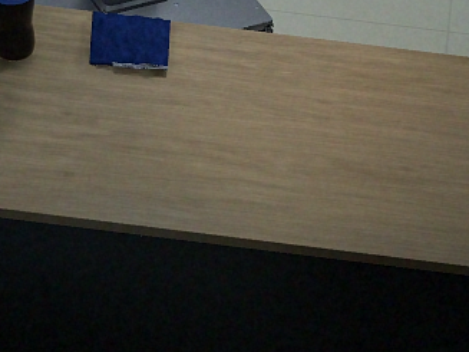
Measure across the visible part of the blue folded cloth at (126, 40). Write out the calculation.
True size ≈ 15.3 cm
Endpoints: (90, 38), (169, 43)
Size in pixels = √((169 - 90)² + (43 - 38)²) = 79 px
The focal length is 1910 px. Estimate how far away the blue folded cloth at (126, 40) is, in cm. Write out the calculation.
Distance = focal length · true size / size in pixels = 1910 · 15.3 / 79 = 369.9 cm
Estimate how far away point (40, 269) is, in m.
3.435
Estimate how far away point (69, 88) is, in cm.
361.8
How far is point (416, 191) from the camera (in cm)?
346.3
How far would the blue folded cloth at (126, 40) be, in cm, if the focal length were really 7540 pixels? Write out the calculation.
Distance = focal length · true size / size in pixels = 7540 · 15.3 / 79 = 1460.3 cm
